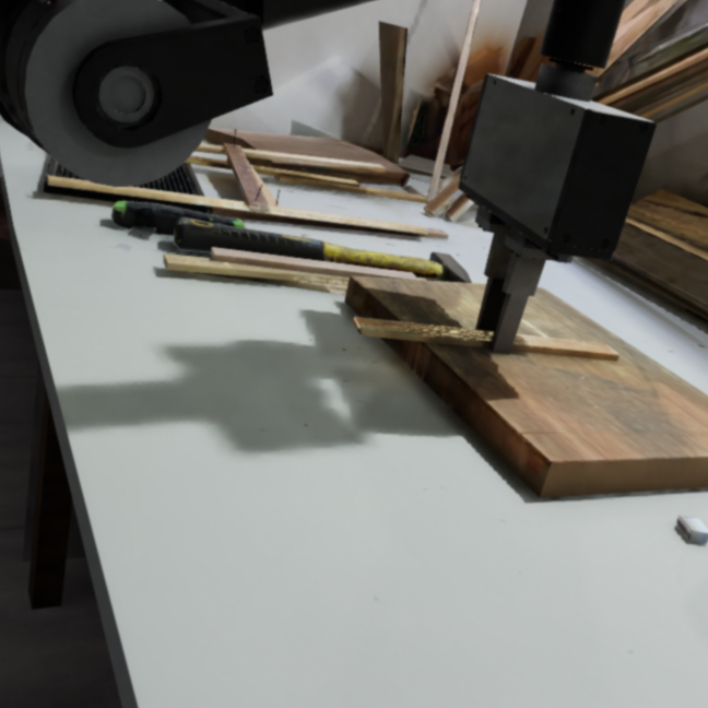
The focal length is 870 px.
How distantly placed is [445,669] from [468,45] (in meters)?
0.973

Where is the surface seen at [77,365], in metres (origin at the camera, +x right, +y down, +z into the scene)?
(-0.161, 0.007, 0.505)

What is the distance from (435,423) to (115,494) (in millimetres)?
213

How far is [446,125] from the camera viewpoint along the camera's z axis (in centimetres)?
113.9

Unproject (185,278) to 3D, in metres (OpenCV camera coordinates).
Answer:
(-0.132, -0.059, 0.680)

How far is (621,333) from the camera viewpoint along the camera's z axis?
78.9 cm

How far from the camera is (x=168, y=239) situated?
29.92 inches

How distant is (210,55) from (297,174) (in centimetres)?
80.5

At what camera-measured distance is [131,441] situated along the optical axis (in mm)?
441

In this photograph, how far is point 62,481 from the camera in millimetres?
1301

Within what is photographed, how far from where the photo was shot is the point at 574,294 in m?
0.879

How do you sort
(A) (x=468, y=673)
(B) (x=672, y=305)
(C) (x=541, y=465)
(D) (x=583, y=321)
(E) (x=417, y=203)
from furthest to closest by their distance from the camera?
(E) (x=417, y=203) → (B) (x=672, y=305) → (D) (x=583, y=321) → (C) (x=541, y=465) → (A) (x=468, y=673)

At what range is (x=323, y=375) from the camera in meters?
0.566

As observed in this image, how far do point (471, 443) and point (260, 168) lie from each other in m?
0.618

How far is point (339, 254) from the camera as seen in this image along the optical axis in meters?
0.764

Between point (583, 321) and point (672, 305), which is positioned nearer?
point (583, 321)

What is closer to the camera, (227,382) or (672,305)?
(227,382)
